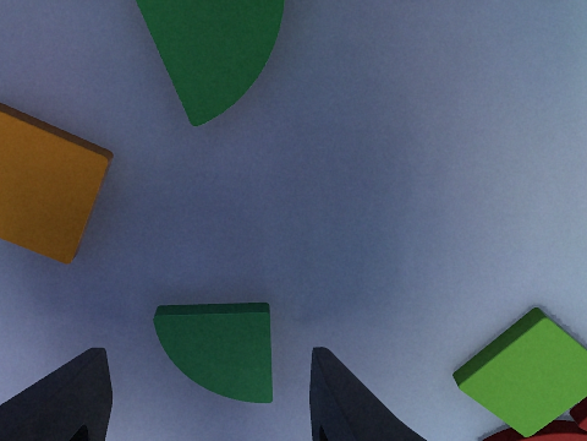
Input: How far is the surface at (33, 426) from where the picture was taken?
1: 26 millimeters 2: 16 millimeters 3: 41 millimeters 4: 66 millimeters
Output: 4: 66 millimeters
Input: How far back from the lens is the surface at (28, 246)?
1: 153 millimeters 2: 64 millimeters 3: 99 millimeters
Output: 3: 99 millimeters
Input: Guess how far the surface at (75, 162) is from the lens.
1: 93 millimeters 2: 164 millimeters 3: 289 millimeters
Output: 1: 93 millimeters
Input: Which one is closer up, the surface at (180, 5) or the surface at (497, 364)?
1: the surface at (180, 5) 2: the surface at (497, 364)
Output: 1: the surface at (180, 5)
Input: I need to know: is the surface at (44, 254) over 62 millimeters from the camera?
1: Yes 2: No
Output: 1: Yes
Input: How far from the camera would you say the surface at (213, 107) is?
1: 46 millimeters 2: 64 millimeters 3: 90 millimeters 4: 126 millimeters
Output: 3: 90 millimeters
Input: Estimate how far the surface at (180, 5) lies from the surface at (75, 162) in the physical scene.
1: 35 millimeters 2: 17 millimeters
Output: 1: 35 millimeters
